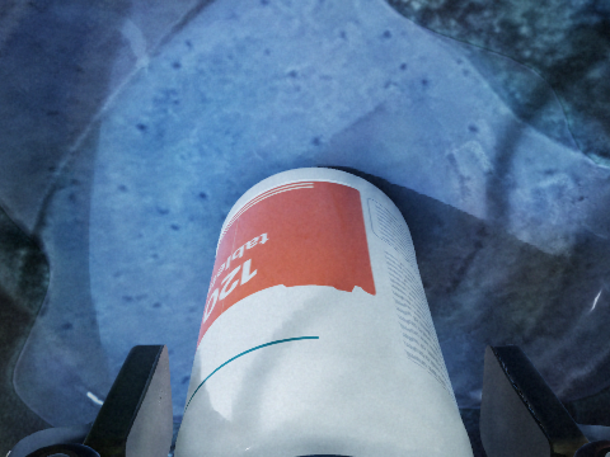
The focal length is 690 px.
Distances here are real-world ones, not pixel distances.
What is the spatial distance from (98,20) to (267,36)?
0.123 ft

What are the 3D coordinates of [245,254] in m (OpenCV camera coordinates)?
(-0.012, 0.005, 0.143)

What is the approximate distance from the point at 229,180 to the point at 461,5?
0.071 m

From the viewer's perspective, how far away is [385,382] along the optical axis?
105 mm

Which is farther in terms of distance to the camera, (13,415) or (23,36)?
(13,415)

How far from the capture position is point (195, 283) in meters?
0.188

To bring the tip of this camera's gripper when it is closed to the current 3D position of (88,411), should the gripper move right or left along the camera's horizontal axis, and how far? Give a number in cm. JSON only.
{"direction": "left", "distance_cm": 6.1}

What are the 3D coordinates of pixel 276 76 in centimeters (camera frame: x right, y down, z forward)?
(-0.7, -3.6, 16.5)

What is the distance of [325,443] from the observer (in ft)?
0.324

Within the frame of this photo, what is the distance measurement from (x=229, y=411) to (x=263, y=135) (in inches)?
3.36

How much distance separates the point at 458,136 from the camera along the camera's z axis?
0.166 m

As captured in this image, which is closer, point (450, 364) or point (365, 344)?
point (365, 344)

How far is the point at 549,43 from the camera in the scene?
0.142 m

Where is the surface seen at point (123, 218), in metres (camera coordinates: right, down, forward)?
(-0.047, -0.002, 0.179)

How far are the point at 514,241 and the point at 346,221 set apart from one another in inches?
1.90

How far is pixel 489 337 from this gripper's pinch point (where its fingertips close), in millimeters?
55

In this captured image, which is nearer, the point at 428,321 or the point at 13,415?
the point at 428,321

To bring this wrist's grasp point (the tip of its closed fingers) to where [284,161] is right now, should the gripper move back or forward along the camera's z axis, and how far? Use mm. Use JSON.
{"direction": "forward", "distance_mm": 31}

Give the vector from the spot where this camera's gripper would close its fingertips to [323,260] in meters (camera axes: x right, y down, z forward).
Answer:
(-0.001, -0.024, -0.013)

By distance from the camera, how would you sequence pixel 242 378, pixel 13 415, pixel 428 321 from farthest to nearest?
pixel 13 415 > pixel 428 321 > pixel 242 378

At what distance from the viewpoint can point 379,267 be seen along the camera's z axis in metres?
0.137

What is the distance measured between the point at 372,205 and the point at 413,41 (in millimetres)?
38

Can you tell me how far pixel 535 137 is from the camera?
6.16 inches

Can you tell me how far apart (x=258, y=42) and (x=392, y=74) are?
3.2 centimetres

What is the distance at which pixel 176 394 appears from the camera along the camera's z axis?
190mm

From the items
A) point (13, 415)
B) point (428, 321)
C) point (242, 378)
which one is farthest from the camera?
point (13, 415)

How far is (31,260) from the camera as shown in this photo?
17.1 cm
